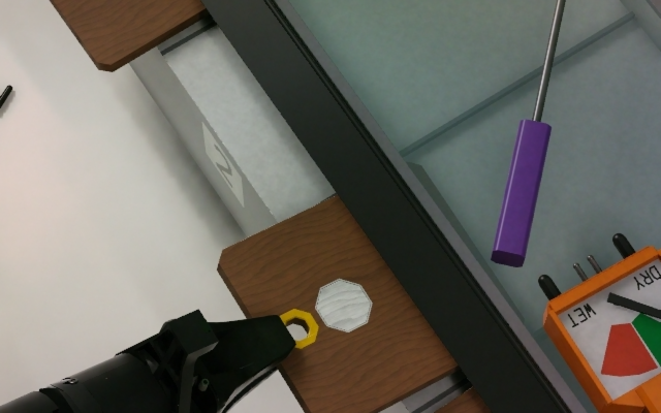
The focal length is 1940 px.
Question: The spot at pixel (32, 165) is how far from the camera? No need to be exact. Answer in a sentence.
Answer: The distance between the lens and the spot at pixel (32, 165) is 1.24 meters.

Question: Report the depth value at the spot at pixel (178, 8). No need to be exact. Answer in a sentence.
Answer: The spot at pixel (178, 8) appears at a camera distance of 1.15 meters.

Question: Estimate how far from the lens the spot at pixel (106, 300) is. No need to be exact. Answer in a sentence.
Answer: The distance between the lens and the spot at pixel (106, 300) is 1.21 meters.

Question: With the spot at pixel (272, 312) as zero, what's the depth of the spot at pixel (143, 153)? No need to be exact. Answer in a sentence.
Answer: The spot at pixel (143, 153) is farther from the camera than the spot at pixel (272, 312) by 0.19 meters.

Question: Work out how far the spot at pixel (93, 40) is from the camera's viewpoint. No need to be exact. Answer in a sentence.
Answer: The estimated depth of the spot at pixel (93, 40) from the camera is 1.14 meters.

